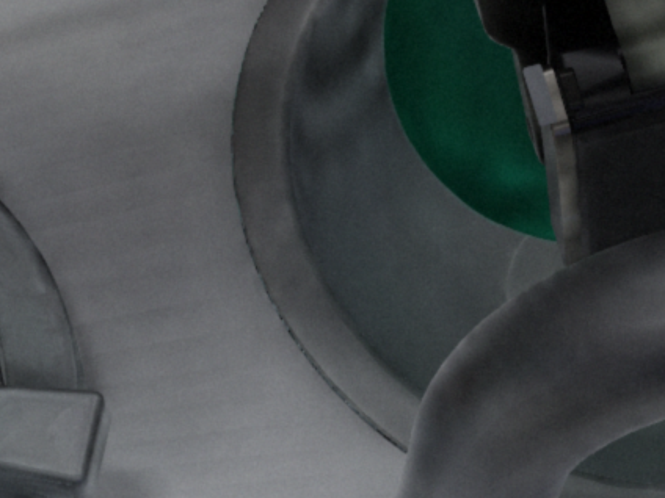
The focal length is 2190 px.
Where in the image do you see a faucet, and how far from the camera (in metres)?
(479, 431), 0.245 metres

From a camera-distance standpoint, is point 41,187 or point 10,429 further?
point 41,187

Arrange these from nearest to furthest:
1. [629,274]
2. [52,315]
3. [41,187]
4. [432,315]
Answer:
[629,274], [52,315], [41,187], [432,315]

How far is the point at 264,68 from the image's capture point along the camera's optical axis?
42.7cm

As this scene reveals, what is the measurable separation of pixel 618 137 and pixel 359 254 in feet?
0.62

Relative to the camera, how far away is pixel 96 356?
39.9 cm

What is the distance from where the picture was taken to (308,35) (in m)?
0.43

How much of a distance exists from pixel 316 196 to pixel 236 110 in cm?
2.9

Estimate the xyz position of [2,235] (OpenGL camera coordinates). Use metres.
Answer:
(-0.060, 0.002, -0.399)

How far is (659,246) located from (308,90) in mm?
215

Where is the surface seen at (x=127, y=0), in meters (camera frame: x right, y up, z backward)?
(-0.041, 0.050, -0.439)

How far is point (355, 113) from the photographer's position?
46.0cm

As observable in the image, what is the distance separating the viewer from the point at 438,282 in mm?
470

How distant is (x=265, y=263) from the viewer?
0.41 metres

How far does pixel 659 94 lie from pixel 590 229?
3.7 cm

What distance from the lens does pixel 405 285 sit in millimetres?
463

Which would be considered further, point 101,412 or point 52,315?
point 52,315

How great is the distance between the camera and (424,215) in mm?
474
